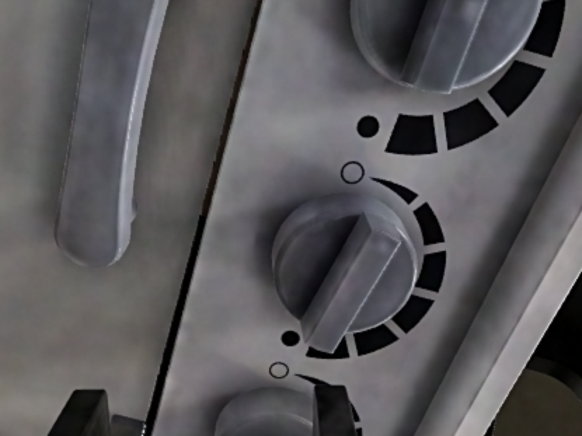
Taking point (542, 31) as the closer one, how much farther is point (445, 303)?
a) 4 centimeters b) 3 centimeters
b
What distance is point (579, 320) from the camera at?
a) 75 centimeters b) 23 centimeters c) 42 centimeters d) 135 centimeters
c
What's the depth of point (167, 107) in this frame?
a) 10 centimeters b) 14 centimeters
b
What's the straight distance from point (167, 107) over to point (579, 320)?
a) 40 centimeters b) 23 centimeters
a
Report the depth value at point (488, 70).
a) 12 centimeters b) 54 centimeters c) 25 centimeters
a
